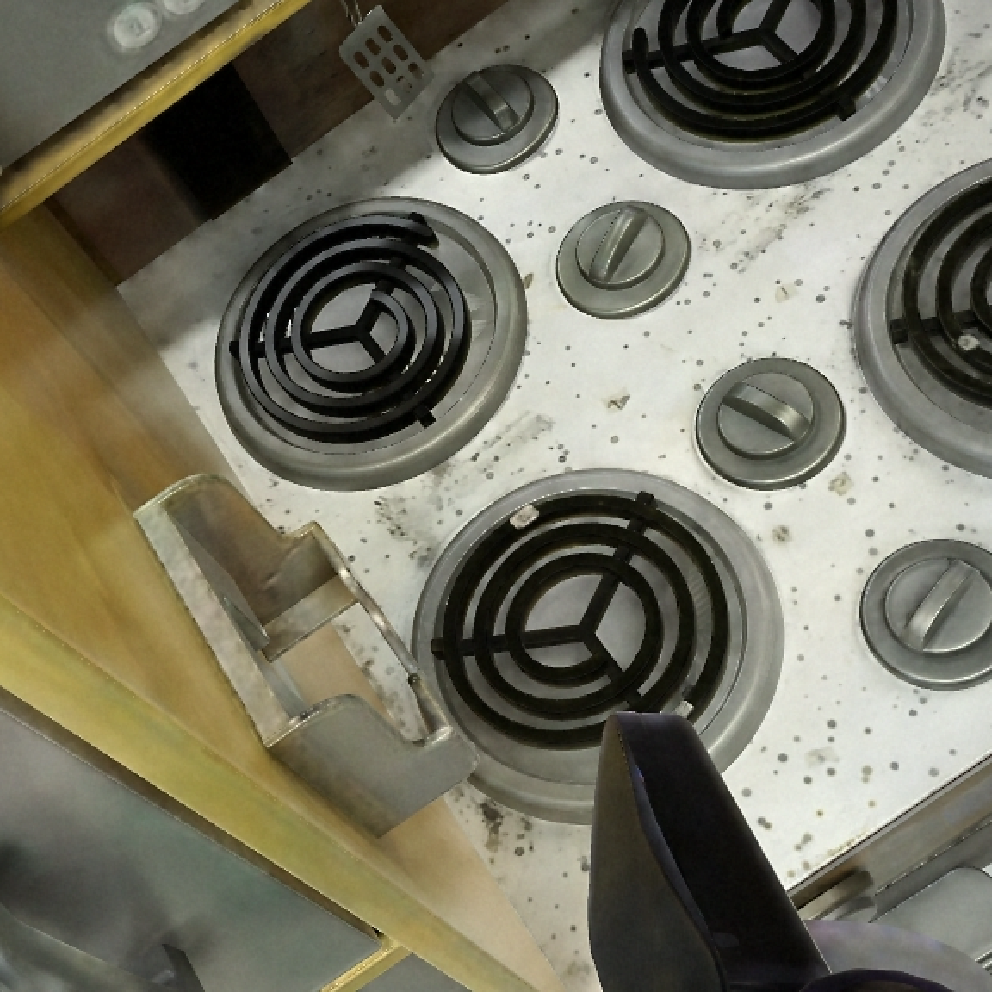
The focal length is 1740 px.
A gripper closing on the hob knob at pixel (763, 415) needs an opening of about 4 centimeters.
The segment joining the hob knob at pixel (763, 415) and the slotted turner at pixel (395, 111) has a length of 19 centimeters.
